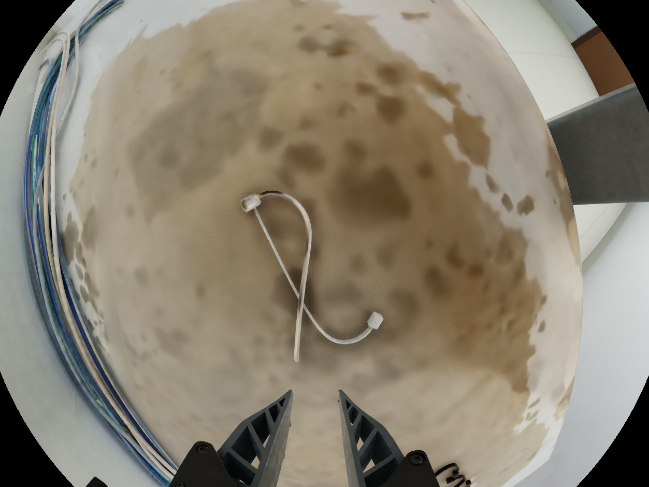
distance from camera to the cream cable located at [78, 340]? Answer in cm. 14.0cm.
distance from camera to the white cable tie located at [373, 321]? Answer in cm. 14.3cm.
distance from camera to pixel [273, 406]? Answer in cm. 9.3cm.
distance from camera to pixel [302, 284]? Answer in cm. 13.9cm.
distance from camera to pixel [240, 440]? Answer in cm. 6.7cm.
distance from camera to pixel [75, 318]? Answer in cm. 14.3cm.
